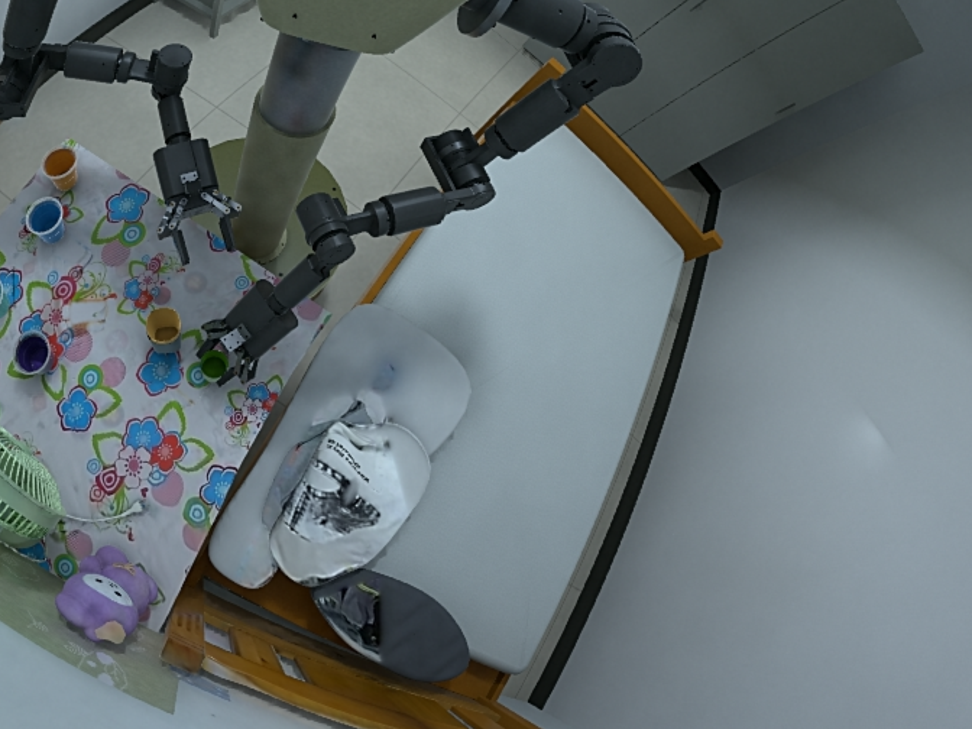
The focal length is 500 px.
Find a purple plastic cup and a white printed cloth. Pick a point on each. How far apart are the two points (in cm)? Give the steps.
Purple plastic cup: at (35, 343), depth ≈ 71.5 cm
White printed cloth: at (336, 527), depth ≈ 107.2 cm
Difference in the image plane ≈ 64.2 cm
Depth difference = 107.2 - 71.5 = 35.7 cm
Distance = sqrt(difference in the image plane^2 + depth difference^2) = sqrt(64.2^2 + 35.7^2) = 73.5 cm
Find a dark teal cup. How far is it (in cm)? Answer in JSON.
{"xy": [164, 333], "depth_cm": 85.2}
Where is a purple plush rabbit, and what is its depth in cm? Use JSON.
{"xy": [107, 614], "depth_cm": 60.3}
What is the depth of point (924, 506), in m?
1.01
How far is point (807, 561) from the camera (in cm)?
130.5
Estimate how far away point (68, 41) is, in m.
1.26
